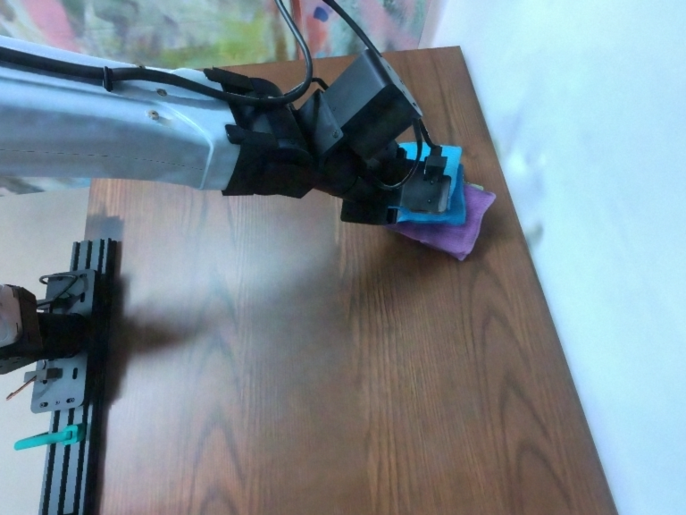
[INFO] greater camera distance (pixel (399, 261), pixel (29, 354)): Pixel (399, 261).
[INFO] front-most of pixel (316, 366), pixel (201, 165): Pixel (201, 165).
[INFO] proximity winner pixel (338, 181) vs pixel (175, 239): Pixel (338, 181).
